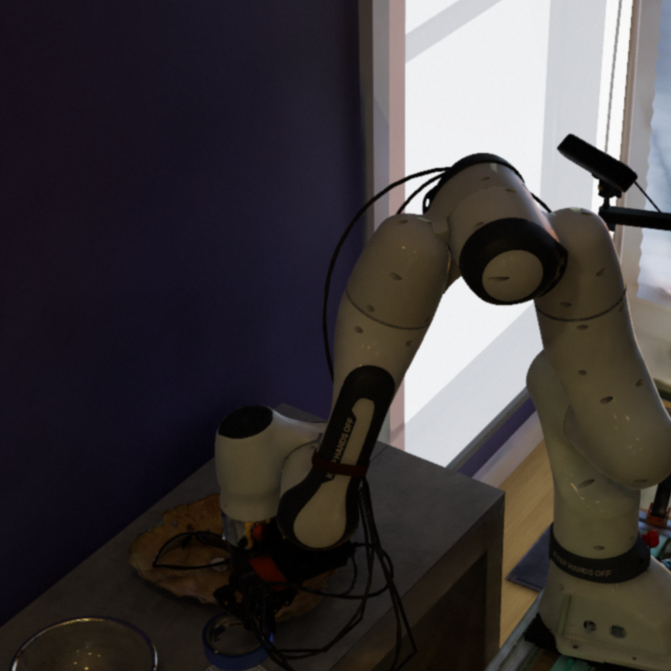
1. How far off is the spot at pixel (208, 149) from whoever took this picture, in feet? Leave out the unit.
8.2
2. In this picture, how far from the camera is the silver metal bowl at (54, 658), in feet? Leave out the unit.
7.4
3. How far away from the viewer does the blue tape at (244, 659) sit, in feet? Leave out the unit.
7.1
4. Please tell me whether the spot at pixel (426, 225) or the spot at pixel (90, 139) is farther from the camera.
spot at pixel (90, 139)
5. So how far is the black sunglasses at (183, 537) from the blue tape at (244, 659), in feet? Leave out the unit.
1.1
6. Tell me how far into the scene the spot at pixel (561, 635) sits, measured from the camera. Measure in feet. Leave out the unit.
7.2
7. If I'm looking through this camera, how far away is the black sunglasses at (183, 537), in feet? Leave out the unit.
8.0
